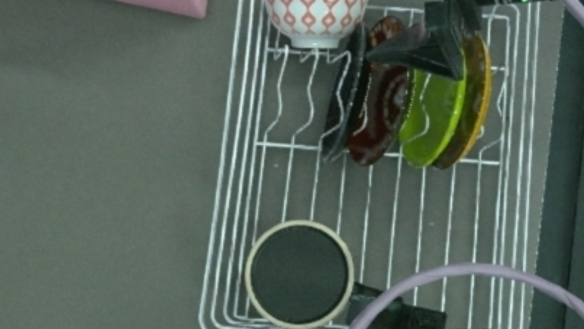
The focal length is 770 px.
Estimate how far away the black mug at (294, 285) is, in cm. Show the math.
Physical span ≈ 10.1 cm
Edge pixels: (259, 312), (346, 245)
Span in the image = √((346 − 259)² + (312 − 245)²) = 110 px
Distance = focal length × physical span / span in the image = 770 × 10.1 / 110 = 70.7 cm
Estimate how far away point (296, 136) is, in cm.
87.7
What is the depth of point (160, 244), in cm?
85.8
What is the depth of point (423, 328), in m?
0.560
